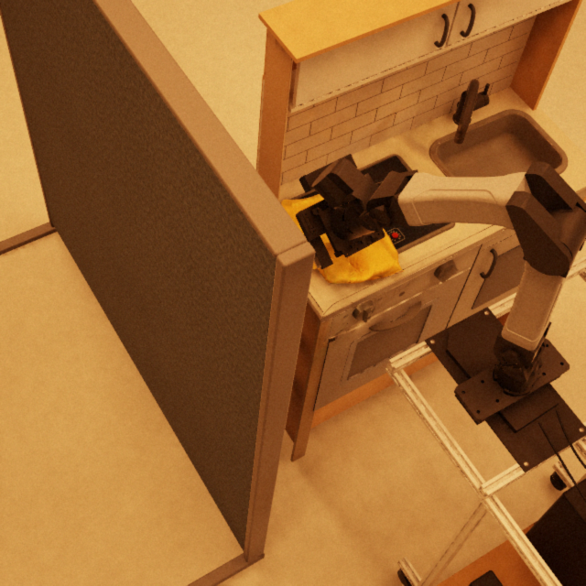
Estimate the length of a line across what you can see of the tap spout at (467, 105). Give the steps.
Actual size ≈ 12.7 cm
Endpoints: (458, 143), (475, 78)
Size in pixels = √((475 − 458)² + (143 − 78)²) = 67 px
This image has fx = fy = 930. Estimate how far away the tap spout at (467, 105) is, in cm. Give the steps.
Depth = focal length × actual size / size in pixels = 930 × 12.7 / 67 = 176.3 cm
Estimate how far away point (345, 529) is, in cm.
209.1
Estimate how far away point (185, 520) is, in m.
2.073
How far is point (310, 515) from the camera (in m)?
2.103
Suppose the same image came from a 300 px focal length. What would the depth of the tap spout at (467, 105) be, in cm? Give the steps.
Depth = focal length × actual size / size in pixels = 300 × 12.7 / 67 = 56.9 cm
